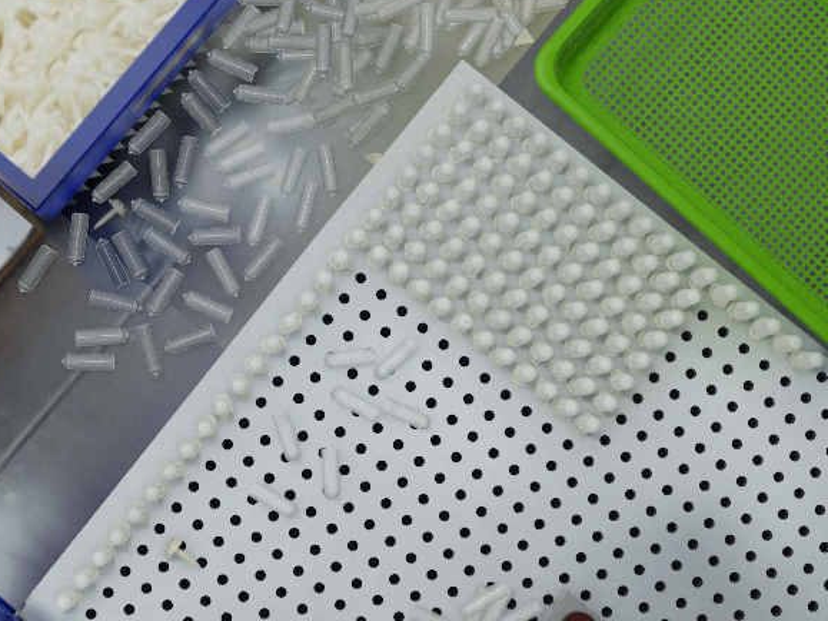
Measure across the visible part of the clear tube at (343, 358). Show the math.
Real span ≈ 4.8 cm
Edges: (322, 362), (374, 354)
Span in pixels = √((374 − 322)² + (362 − 354)²) = 53 px
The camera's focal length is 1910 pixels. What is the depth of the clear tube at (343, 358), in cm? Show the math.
Depth = focal length × real span / span in pixels = 1910 × 4.8 / 53 = 173.0 cm
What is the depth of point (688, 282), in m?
1.772
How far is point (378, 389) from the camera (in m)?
1.802
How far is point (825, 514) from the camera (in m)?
1.764
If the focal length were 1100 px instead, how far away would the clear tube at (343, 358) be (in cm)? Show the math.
Depth = focal length × real span / span in pixels = 1100 × 4.8 / 53 = 99.6 cm
